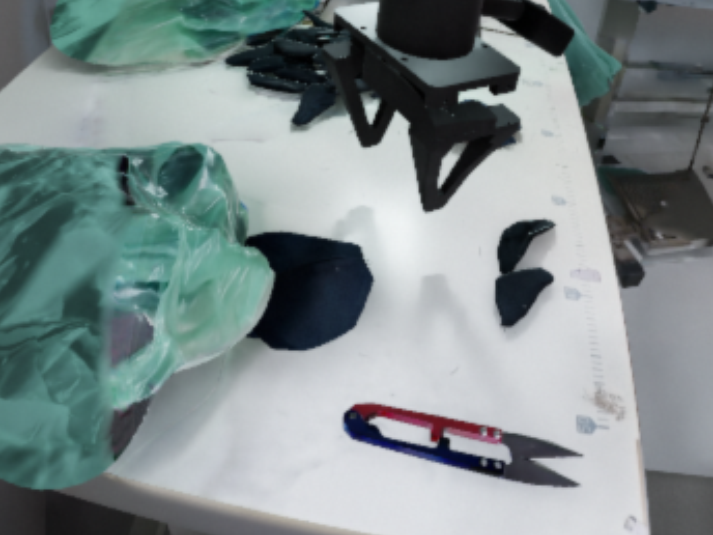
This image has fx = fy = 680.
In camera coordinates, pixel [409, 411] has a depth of 32.4 cm.
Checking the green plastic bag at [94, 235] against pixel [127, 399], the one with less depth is pixel [127, 399].
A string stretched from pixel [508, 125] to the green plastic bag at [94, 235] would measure 22.7 cm.
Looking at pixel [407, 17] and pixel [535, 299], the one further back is pixel [535, 299].
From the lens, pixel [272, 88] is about 56.4 cm away.
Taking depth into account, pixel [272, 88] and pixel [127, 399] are 37.9 cm apart.
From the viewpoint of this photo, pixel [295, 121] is 52.5 cm away.
